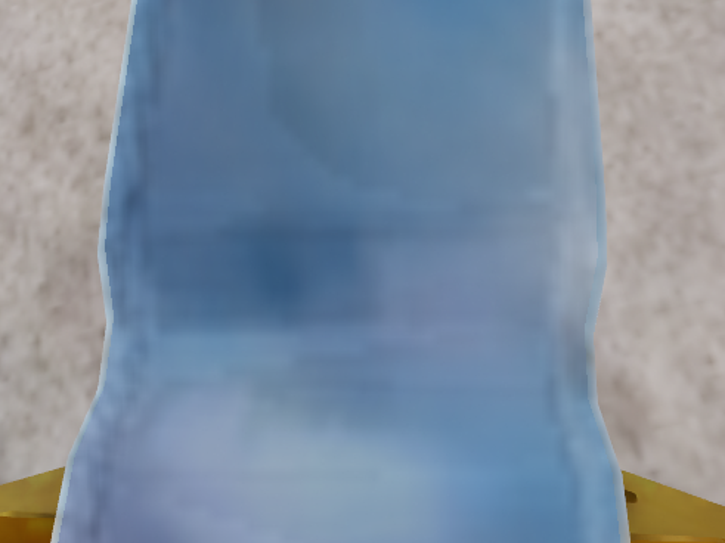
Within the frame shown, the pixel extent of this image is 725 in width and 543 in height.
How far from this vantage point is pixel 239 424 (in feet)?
0.181

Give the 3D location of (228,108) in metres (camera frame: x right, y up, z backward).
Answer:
(-0.010, 0.012, -0.062)

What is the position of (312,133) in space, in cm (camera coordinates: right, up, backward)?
(-0.4, 1.0, -6.1)

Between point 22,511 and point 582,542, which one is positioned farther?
point 22,511

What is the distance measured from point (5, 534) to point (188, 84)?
0.043m

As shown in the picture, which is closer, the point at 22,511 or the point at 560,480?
the point at 560,480

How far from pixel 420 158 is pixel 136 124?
0.83 inches

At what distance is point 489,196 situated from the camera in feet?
0.194

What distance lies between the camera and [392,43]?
0.063m

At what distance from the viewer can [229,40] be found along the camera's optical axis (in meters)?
0.064

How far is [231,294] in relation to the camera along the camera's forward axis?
0.058 meters

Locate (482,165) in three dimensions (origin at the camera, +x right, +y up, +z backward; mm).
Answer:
(9, 8, -60)

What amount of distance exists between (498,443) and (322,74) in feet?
0.097

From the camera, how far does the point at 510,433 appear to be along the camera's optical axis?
55 mm

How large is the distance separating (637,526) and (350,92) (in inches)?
1.74

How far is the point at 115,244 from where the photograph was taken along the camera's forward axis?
6.0cm

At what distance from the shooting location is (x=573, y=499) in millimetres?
53

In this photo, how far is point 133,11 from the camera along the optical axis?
0.220ft

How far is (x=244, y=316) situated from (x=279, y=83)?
0.018m
